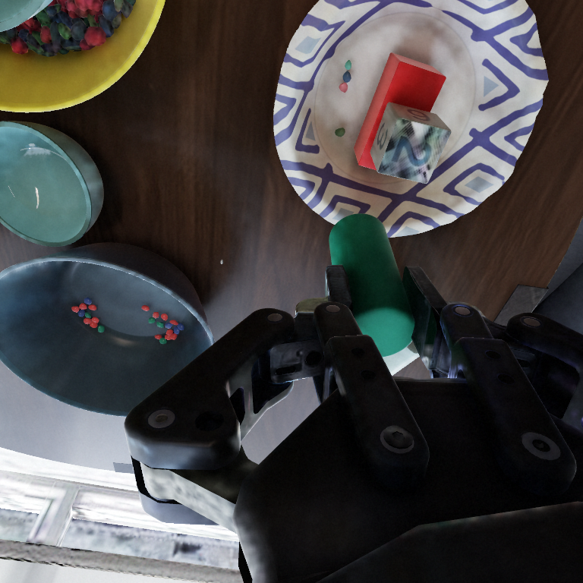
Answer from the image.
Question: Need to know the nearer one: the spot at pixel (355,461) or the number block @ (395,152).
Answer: The nearer one is the spot at pixel (355,461).

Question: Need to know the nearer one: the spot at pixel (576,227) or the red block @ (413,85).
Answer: The nearer one is the red block @ (413,85).

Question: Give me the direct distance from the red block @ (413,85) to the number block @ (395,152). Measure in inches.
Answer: Best guess: 1.6 inches.

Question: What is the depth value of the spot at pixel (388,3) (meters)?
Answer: Approximately 0.210 meters.

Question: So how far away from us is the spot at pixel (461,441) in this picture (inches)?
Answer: It's roughly 3.2 inches from the lens.

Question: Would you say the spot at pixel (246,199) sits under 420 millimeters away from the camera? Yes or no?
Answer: Yes.

